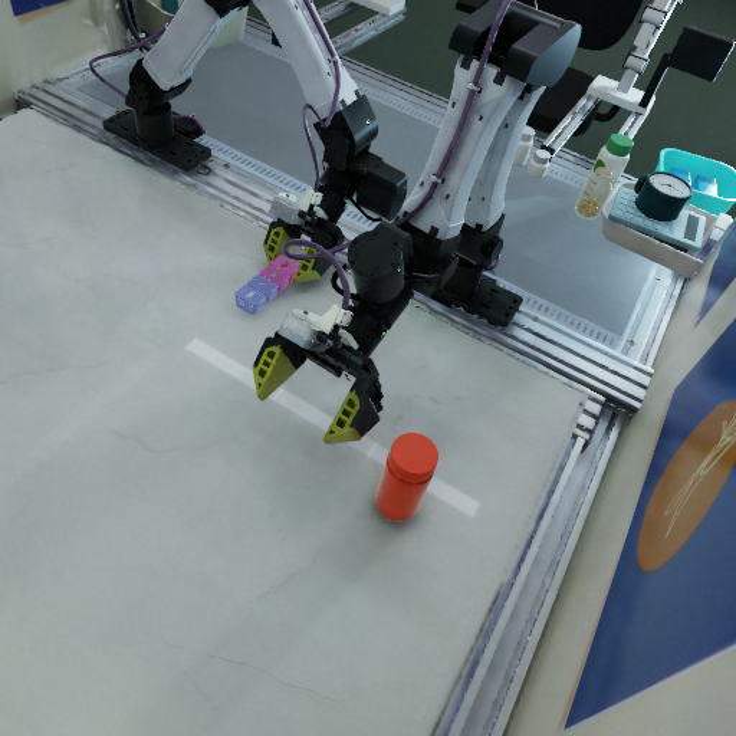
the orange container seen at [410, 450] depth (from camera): 64.4cm
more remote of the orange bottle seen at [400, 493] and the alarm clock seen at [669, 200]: The alarm clock
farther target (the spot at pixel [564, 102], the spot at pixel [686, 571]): The spot at pixel [564, 102]
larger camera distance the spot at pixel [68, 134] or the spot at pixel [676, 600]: The spot at pixel [68, 134]
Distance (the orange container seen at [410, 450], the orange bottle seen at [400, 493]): 5.2cm
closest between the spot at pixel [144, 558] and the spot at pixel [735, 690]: The spot at pixel [735, 690]
